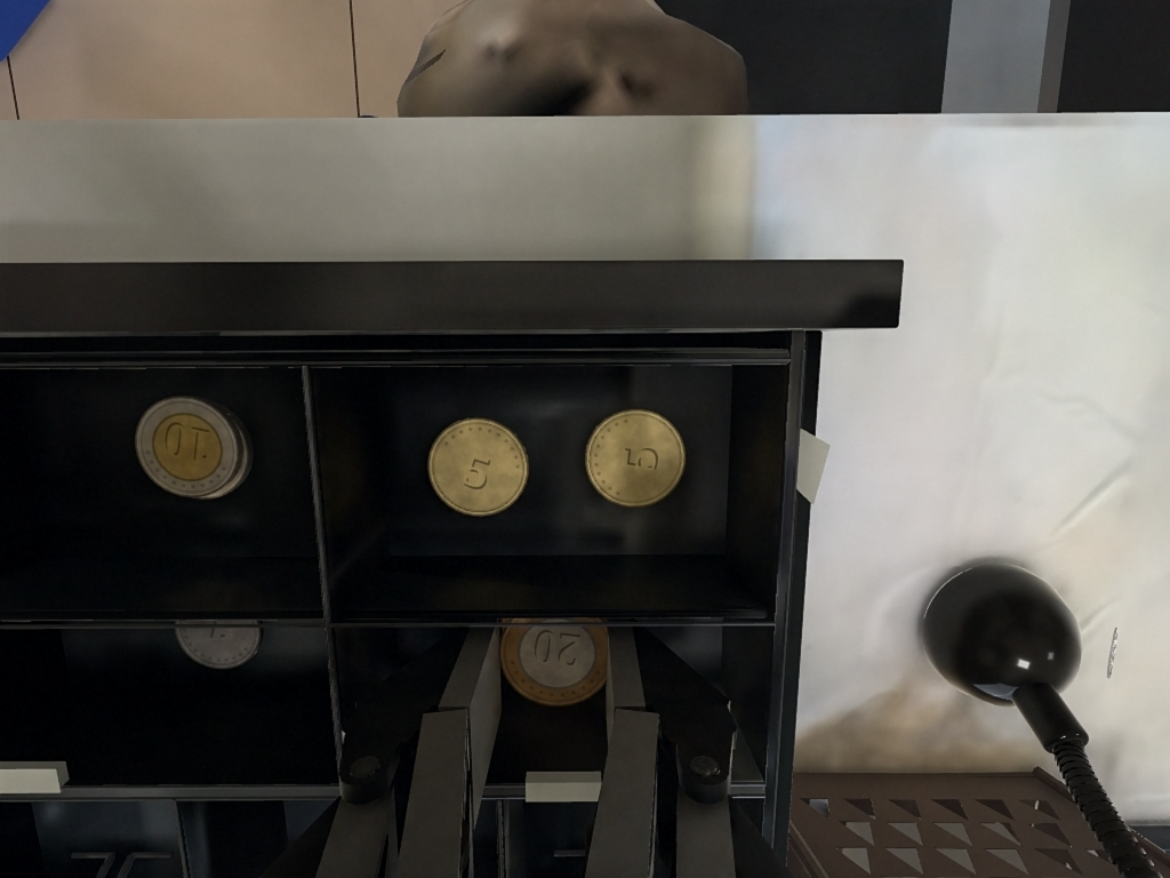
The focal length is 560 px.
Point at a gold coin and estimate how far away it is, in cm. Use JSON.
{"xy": [642, 440], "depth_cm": 14.8}
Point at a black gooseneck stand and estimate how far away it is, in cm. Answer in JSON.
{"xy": [1036, 644], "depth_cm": 16.9}
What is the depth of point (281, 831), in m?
0.169
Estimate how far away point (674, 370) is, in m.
0.148
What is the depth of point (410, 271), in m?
0.104
